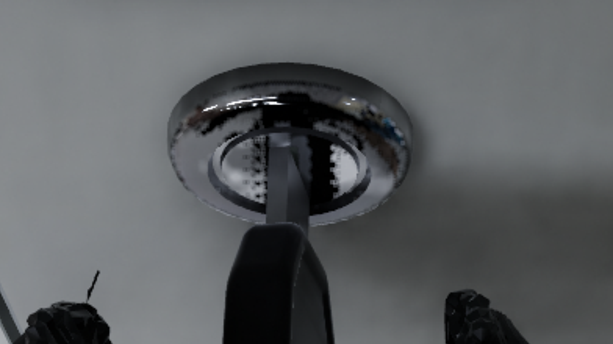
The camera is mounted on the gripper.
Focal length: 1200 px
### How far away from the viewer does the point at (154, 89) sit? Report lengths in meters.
approx. 0.105 m

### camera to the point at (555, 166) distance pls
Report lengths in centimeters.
approx. 11.4 cm

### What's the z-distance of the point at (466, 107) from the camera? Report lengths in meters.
approx. 0.106 m

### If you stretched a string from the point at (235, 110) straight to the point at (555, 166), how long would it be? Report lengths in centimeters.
approx. 3.2 cm

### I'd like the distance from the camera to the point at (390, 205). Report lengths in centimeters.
approx. 12.0 cm

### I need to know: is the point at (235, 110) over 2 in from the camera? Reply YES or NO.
YES

